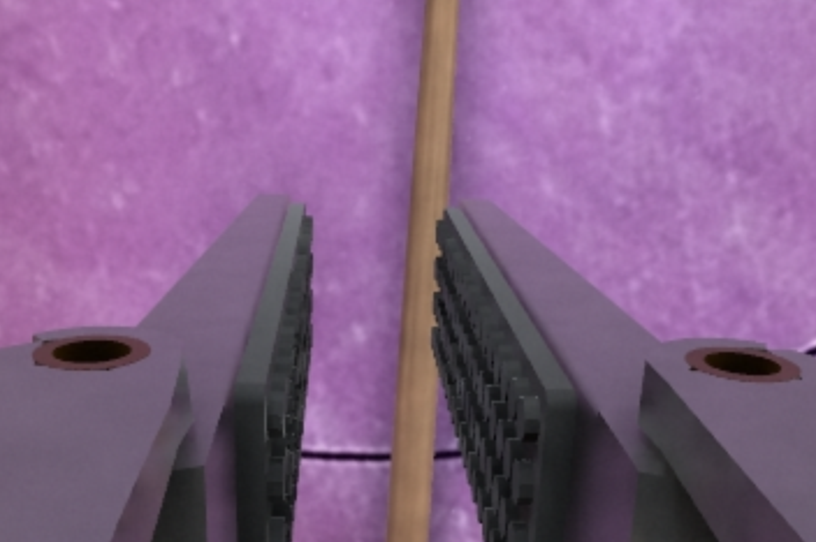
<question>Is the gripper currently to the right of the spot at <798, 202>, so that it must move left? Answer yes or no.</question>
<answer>No</answer>
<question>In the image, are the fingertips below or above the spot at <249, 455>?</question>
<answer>In the image, the fingertips are above the spot at <249, 455>.</answer>
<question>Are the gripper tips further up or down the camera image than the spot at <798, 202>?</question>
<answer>The gripper tips are further down in the camera image.</answer>
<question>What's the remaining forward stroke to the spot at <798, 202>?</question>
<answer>1.2 inches from the fingertips.</answer>
